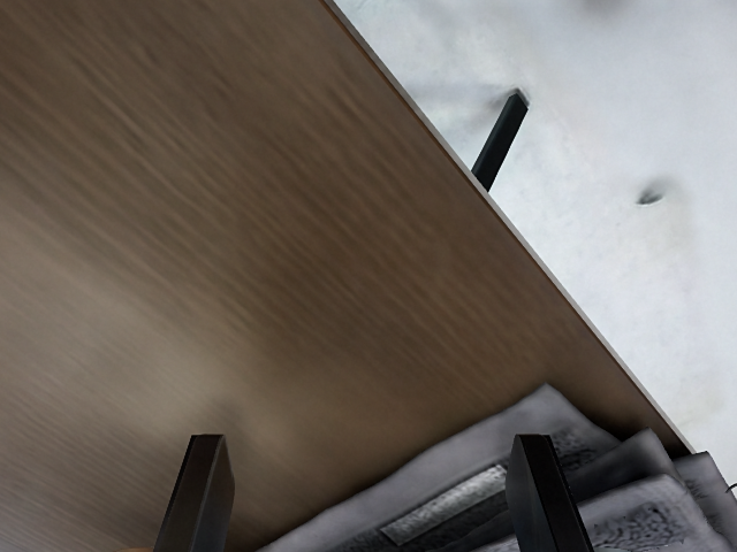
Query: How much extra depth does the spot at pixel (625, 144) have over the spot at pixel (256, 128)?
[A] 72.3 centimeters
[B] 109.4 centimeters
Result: A
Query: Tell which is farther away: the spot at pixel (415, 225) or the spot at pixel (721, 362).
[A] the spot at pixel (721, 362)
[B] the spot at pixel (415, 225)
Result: A
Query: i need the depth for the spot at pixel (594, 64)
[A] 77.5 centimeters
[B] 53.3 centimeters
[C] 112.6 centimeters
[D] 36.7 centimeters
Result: A
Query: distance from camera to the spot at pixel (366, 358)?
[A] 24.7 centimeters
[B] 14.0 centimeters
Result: B
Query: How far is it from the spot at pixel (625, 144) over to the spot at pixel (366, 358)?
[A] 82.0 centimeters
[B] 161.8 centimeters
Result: A
